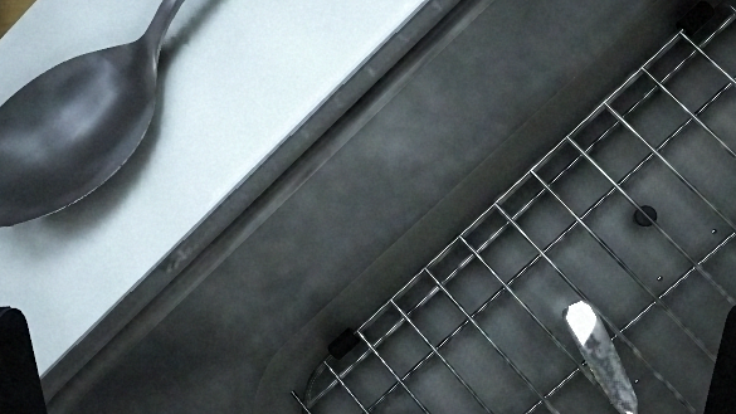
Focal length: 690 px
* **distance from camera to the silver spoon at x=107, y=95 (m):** 0.20
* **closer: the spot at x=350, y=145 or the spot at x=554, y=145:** spot at x=350, y=145
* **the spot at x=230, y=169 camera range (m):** 0.20
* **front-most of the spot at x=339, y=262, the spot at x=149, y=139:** spot at x=149, y=139
